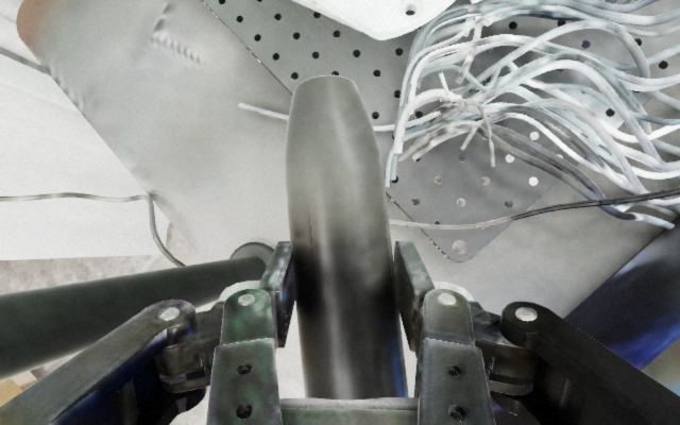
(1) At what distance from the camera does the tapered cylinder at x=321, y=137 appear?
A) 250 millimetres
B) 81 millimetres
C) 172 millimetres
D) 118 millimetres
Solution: D) 118 millimetres
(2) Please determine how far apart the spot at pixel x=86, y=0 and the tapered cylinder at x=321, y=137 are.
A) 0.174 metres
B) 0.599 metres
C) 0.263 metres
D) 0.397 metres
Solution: D) 0.397 metres
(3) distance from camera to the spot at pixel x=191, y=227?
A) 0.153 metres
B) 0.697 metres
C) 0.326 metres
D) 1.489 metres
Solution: C) 0.326 metres
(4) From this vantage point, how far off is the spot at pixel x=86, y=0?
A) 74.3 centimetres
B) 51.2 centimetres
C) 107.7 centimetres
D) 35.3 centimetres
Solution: D) 35.3 centimetres
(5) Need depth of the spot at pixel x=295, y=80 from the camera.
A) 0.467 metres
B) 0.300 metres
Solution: B) 0.300 metres
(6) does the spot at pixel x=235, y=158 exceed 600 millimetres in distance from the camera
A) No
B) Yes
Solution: A) No
